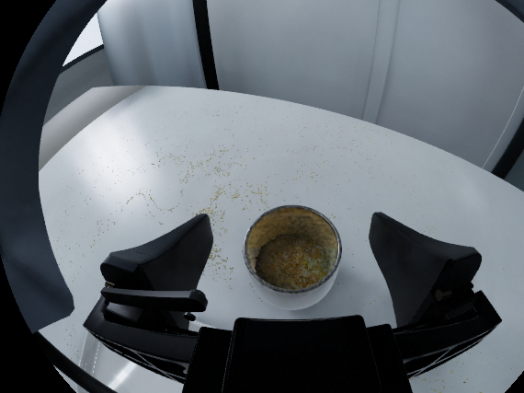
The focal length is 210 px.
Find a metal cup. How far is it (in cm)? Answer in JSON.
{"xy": [311, 229], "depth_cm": 17.1}
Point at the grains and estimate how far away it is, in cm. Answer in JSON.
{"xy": [288, 263], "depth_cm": 16.0}
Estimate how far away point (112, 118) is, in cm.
48.4
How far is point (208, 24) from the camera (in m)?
0.768
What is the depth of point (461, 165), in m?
0.304
